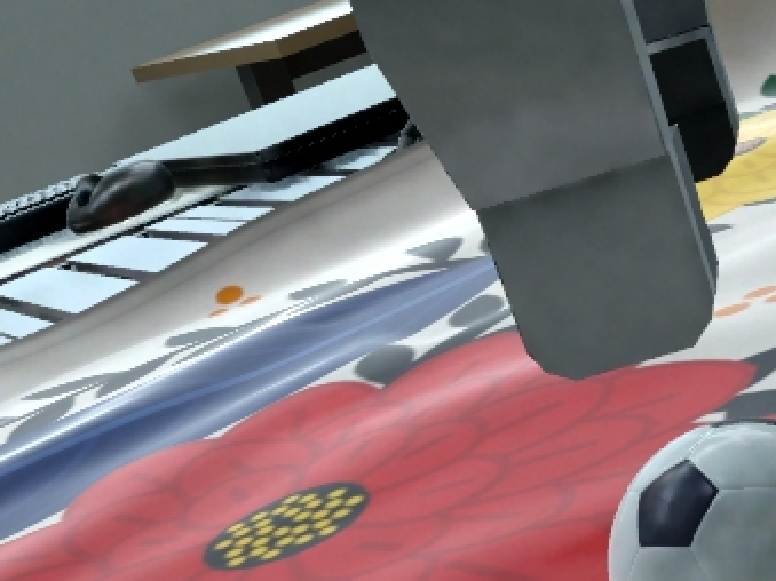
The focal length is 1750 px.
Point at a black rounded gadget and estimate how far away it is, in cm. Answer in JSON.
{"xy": [124, 200], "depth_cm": 88.1}
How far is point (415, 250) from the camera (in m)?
0.565
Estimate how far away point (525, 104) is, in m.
0.146
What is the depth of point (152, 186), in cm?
89.6
